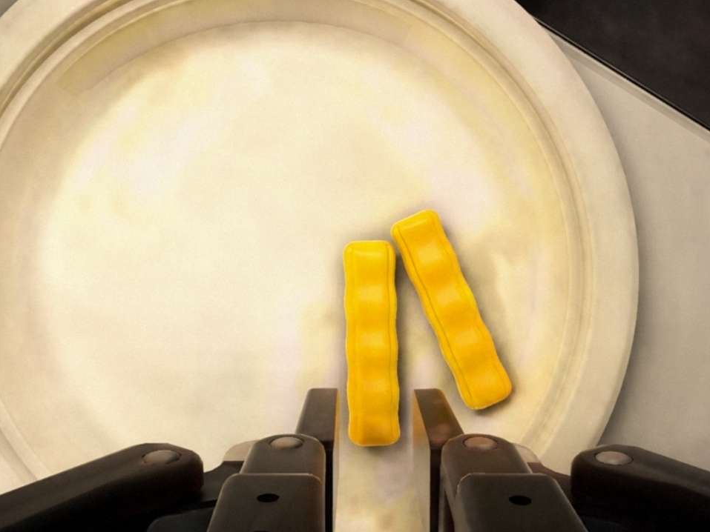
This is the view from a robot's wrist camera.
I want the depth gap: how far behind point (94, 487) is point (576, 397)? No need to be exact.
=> Approximately 3 inches
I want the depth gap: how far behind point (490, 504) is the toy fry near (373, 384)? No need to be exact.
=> Approximately 4 inches
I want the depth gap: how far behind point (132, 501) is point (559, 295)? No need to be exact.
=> Approximately 3 inches
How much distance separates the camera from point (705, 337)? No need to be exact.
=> Approximately 7 inches
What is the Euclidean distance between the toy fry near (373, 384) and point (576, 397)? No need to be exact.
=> Approximately 2 inches
